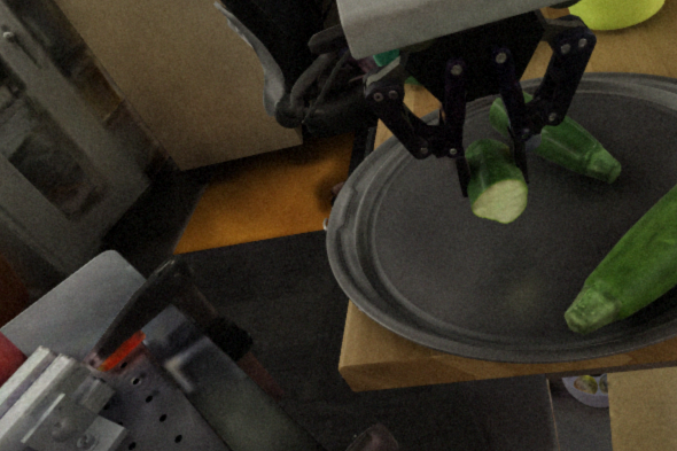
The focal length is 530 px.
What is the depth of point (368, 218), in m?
0.471
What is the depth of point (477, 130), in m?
0.516
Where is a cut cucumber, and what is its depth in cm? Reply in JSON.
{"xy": [492, 192], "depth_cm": 35.2}
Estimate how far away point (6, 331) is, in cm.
51.7
